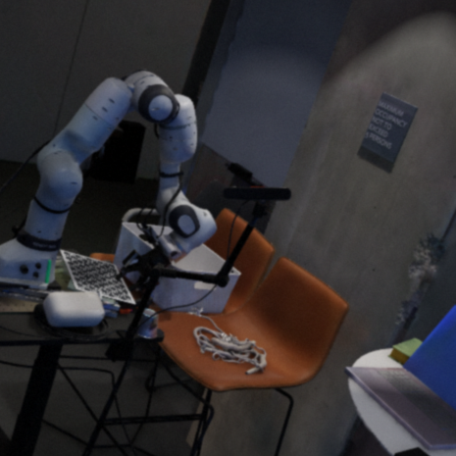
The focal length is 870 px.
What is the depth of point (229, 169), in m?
4.293
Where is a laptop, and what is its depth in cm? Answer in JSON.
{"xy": [441, 391], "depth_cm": 212.8}
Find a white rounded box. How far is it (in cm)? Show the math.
Location: (89, 311)
Edges: (33, 310), (103, 308)
Size in the image = sqrt((103 - 33)^2 + (310 - 308)^2) = 70 px
Actual size: about 19.8 cm
Distance from the camera = focal length * actual size / size in the image = 870 * 19.8 / 70 = 246.1 cm
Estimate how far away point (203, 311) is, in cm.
298.7
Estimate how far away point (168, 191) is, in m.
2.690
